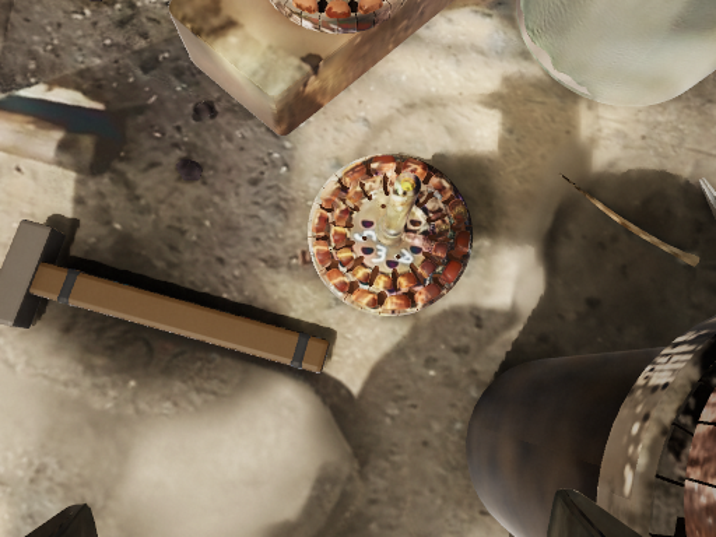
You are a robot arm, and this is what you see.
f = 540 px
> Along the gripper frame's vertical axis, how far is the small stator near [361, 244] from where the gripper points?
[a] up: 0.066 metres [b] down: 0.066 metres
b
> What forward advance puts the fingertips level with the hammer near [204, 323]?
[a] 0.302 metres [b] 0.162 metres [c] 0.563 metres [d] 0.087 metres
a
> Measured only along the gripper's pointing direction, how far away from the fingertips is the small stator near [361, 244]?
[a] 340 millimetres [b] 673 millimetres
a
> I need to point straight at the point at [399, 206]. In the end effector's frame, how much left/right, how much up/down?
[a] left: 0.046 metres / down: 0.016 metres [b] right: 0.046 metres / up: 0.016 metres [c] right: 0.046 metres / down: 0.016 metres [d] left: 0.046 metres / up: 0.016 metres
c
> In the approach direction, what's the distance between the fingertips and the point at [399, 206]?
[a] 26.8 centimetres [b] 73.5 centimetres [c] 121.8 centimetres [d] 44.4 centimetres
a
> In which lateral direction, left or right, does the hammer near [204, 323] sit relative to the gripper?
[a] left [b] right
a
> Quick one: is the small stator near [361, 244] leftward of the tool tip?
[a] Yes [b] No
b
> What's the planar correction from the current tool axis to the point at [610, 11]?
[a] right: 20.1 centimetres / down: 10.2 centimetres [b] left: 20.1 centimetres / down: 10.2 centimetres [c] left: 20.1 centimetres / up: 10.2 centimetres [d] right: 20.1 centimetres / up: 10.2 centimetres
d
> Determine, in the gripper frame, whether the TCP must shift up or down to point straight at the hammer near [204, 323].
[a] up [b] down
b
